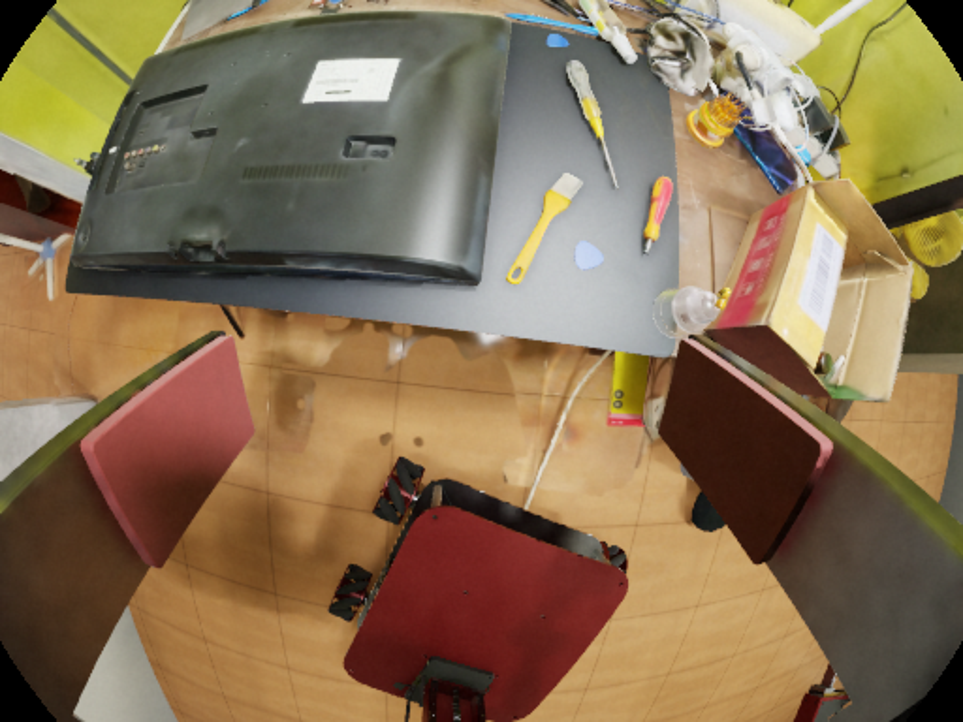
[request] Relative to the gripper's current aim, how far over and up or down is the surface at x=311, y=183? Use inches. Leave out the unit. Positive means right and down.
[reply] [-5.1, -2.6]
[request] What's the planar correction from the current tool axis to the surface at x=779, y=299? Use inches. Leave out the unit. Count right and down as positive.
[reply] [+10.9, +0.7]
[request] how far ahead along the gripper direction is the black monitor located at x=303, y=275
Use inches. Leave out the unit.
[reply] 10.8
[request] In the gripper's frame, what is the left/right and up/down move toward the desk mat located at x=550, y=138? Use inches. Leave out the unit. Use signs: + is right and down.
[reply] [+3.8, -4.6]
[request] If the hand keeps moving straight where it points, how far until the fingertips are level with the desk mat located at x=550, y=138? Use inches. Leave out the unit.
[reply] 13.6
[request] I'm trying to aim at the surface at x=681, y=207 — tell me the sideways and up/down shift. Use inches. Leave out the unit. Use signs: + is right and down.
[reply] [+9.8, -2.1]
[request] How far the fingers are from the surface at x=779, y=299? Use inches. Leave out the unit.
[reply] 13.1
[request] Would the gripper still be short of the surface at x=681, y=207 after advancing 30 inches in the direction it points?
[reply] no
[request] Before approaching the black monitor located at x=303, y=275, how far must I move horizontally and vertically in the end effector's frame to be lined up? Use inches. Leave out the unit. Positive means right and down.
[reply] [-5.7, +0.7]
